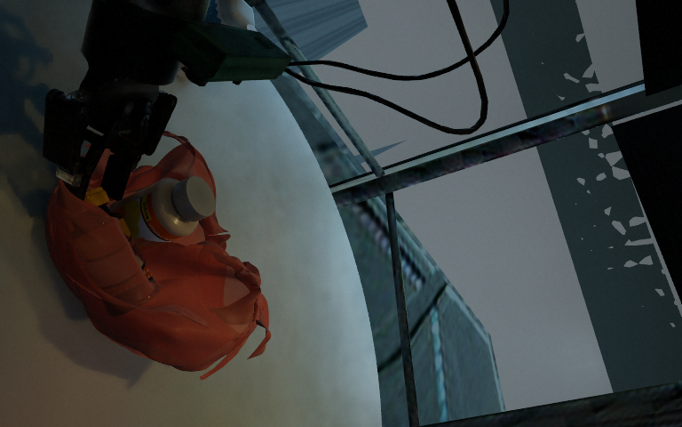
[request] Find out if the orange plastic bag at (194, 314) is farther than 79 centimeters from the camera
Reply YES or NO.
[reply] NO.
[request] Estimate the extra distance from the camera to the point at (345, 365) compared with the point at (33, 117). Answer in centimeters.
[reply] 48.6 centimeters.
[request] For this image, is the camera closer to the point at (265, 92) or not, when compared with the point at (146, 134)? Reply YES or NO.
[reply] NO.
